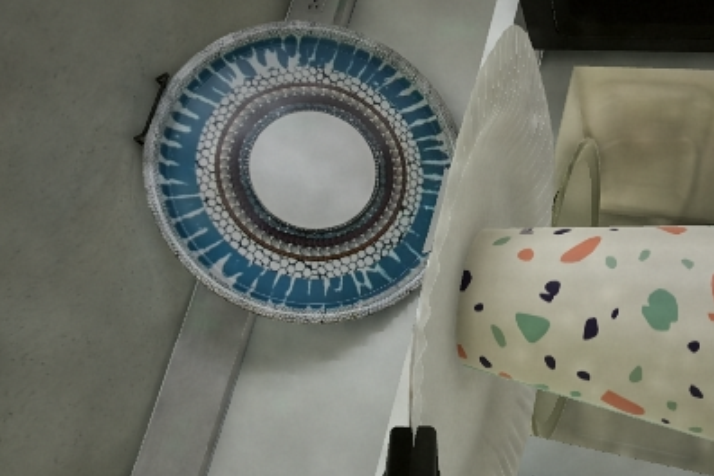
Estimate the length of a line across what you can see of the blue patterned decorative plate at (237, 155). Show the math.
Actual size ≈ 42.9 cm
Edges: (257, 315), (329, 23)
Size in pixels = √((329 − 257)² + (315 − 23)²) = 301 px
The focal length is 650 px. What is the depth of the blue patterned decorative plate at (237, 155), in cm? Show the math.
Depth = focal length × actual size ÷ size in pixels = 650 × 42.9 ÷ 301 = 92.6 cm
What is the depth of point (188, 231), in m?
0.849
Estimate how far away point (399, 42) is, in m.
1.030
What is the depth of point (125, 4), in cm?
78.9
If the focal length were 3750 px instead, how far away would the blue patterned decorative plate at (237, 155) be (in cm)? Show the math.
Depth = focal length × actual size ÷ size in pixels = 3750 × 42.9 ÷ 301 = 534.5 cm
